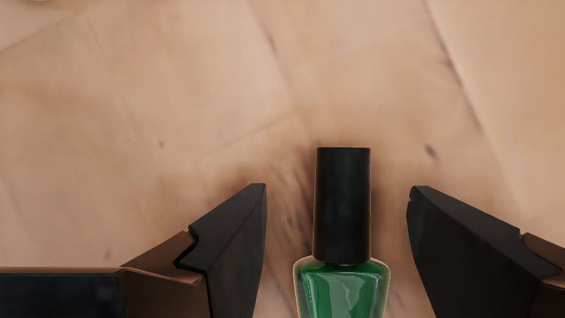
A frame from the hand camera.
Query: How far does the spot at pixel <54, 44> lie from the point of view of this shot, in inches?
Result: About 4.9 inches.
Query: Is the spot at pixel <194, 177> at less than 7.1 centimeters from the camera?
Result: no
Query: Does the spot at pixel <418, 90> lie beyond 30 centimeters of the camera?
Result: no
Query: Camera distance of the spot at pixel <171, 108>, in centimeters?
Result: Depth: 12.2 centimeters.
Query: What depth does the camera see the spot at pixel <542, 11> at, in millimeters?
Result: Roughly 115 millimeters from the viewpoint.
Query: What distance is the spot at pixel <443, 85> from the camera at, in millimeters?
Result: The camera is 118 millimeters from the spot at pixel <443, 85>.
